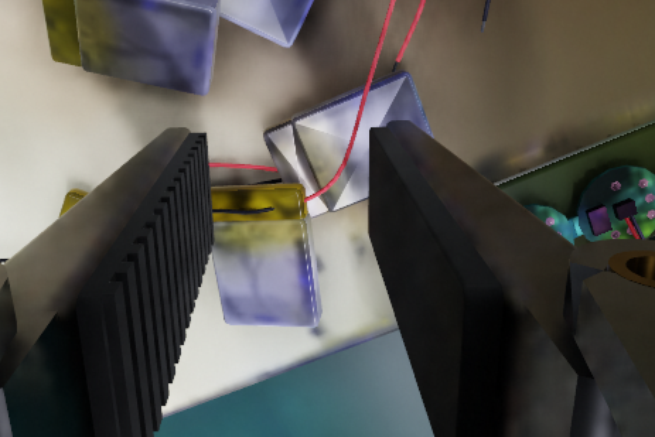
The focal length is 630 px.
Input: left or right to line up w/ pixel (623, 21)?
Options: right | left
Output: right
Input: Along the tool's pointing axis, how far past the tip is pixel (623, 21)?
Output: 13 millimeters
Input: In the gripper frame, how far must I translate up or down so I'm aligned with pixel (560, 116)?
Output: 10 millimeters up
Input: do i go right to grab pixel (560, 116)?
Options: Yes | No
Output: Yes
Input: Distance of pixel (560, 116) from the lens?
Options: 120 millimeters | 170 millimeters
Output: 120 millimeters
